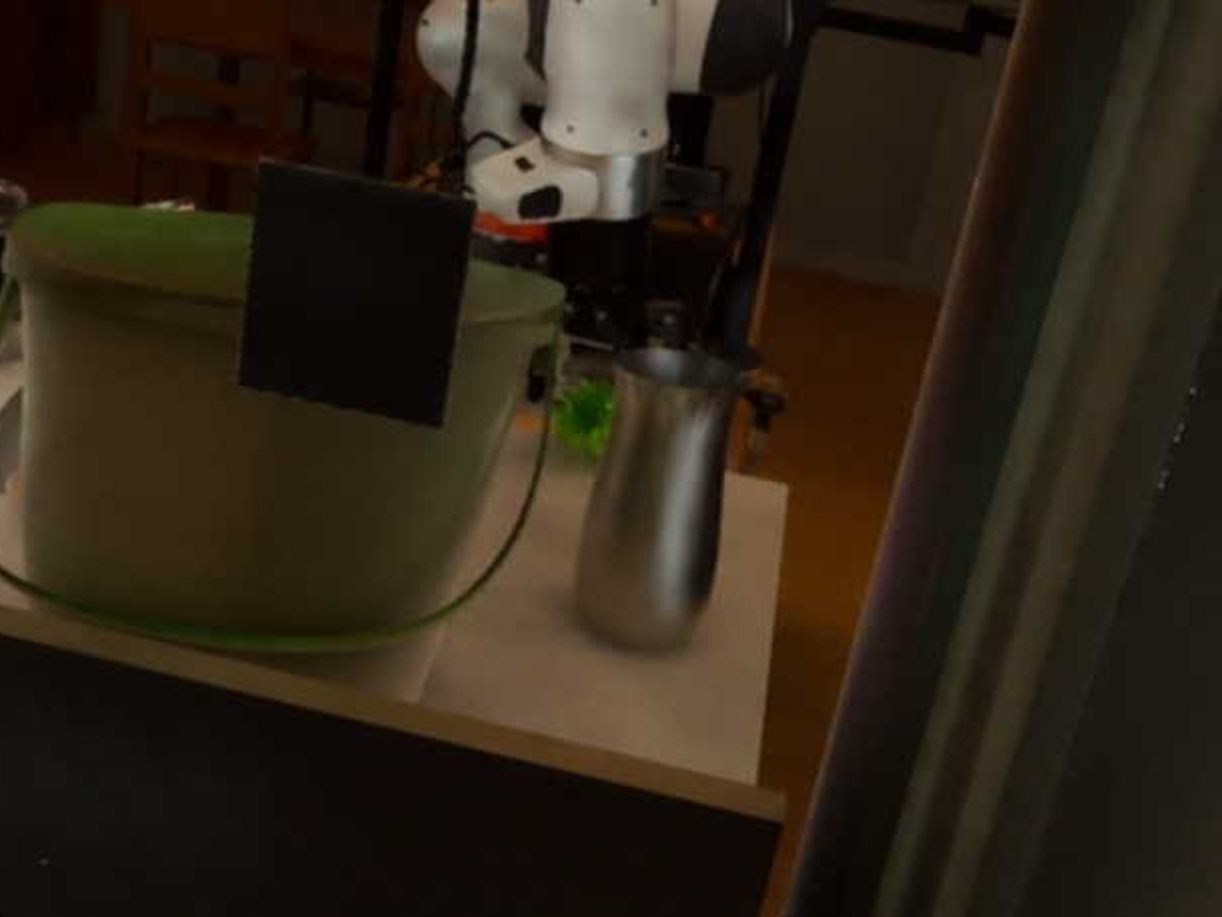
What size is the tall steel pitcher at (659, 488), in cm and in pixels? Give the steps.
True span ≈ 17.6 cm
Endpoints: (630, 643), (685, 351)
Apparent span = √((685 - 630)² + (643 - 351)²) = 297 px
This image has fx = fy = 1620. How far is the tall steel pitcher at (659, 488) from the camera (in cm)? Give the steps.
Depth = focal length · true span / apparent span = 1620 · 17.6 / 297 = 96.0 cm
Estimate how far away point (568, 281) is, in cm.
113.1
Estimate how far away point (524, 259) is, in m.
1.774
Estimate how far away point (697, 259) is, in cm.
194.2
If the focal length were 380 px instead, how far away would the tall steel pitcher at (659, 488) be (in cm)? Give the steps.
Depth = focal length · true span / apparent span = 380 · 17.6 / 297 = 22.5 cm
